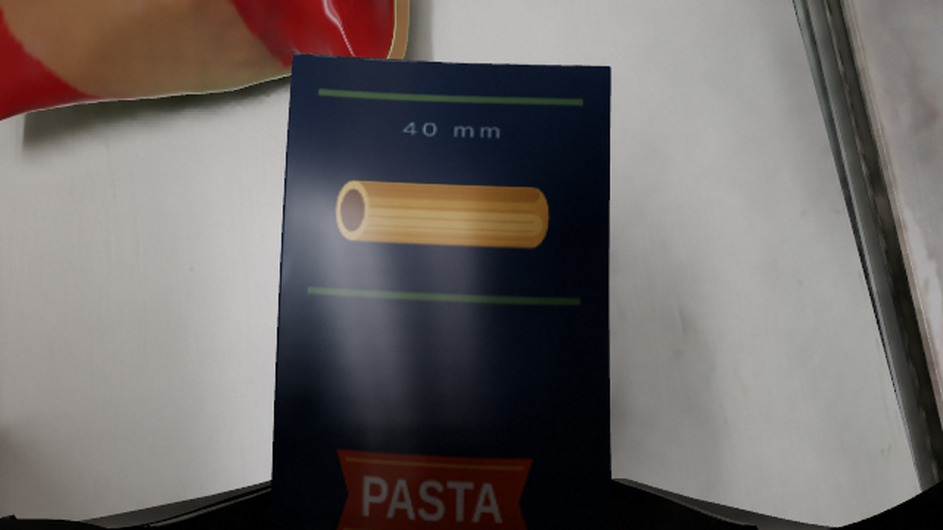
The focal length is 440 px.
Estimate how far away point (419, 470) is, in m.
0.089
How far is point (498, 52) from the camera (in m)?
0.253
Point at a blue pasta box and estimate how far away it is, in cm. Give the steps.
Pixel: (398, 299)
Edges: (278, 291), (609, 291)
Span in the image = 609 - 278 = 331 px
Actual span ~ 7.1 cm
Distance from the camera = focal length * actual span / span in the image = 440 * 7.1 / 331 = 9.4 cm
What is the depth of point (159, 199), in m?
0.237
